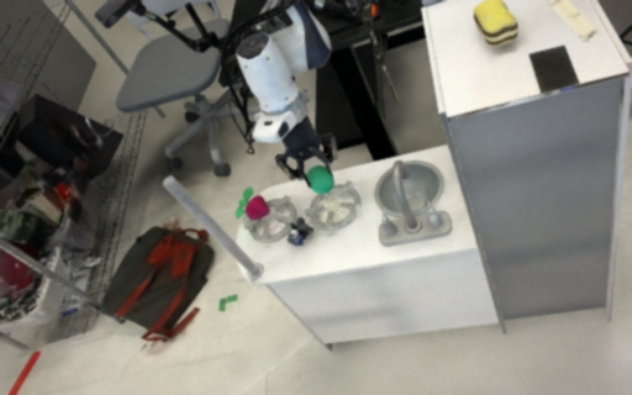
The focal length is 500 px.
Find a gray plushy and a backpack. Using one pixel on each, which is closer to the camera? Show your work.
Gray plushy: pixel (295, 240), depth ≈ 118.2 cm
Backpack: pixel (163, 290), depth ≈ 181.8 cm
Compare the depths: 118.2 < 181.8
Closer to the camera: gray plushy
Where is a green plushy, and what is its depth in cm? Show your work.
Pixel: (315, 174)
Edge pixels: (320, 165), (320, 193)
Apparent size = 193 − 165 = 28 px
True size ≈ 6.5 cm
Distance = focal length × true size / apparent size = 500 × 6.5 / 28 = 116.1 cm
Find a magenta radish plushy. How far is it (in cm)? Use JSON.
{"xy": [256, 204], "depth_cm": 125.3}
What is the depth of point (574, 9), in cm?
76.8
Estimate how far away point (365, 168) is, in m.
1.27
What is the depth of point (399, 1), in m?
1.18
